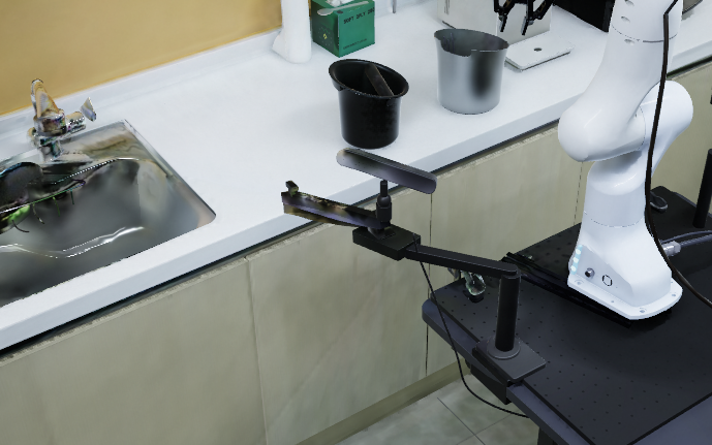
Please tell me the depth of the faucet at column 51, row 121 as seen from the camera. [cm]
208 centimeters.
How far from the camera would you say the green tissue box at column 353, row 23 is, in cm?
268 centimeters.
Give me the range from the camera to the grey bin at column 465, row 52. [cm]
256 centimeters.
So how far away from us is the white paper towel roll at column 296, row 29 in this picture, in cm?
263 centimeters.
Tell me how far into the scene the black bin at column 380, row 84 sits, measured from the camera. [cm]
233 centimeters.
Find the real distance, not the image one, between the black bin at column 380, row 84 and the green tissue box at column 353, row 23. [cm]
41 centimeters.
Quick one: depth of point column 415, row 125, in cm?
246 centimeters.
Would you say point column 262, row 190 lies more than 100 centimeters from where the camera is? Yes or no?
Yes.
